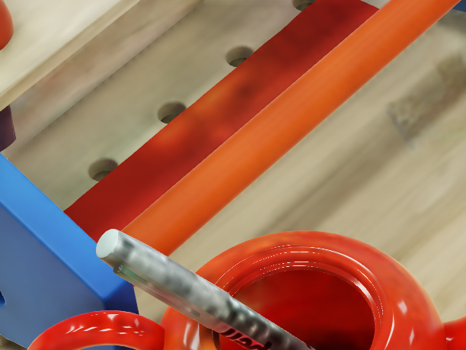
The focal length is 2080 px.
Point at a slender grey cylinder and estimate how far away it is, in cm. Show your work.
Position in the image: (142, 258)
Endpoints: (211, 328), (230, 295)
Size in the image = √((230 − 211)² + (328 − 295)²) = 38 px
Physical size ≈ 1.2 cm
Distance = focal length × physical size / size in the image = 2080 × 1.2 / 38 = 65.7 cm
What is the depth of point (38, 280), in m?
0.718
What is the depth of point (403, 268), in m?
0.698
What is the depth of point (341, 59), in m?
0.775
